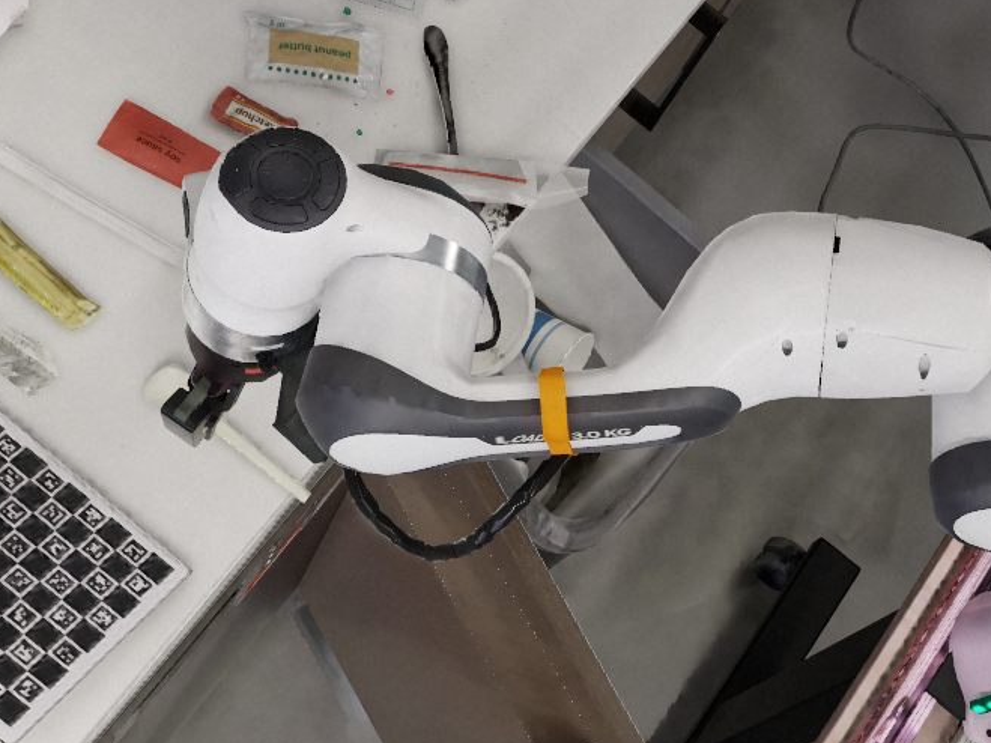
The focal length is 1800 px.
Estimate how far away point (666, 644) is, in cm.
240.6
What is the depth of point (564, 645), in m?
1.492
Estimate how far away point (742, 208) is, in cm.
264.3
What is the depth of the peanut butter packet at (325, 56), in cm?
148.2
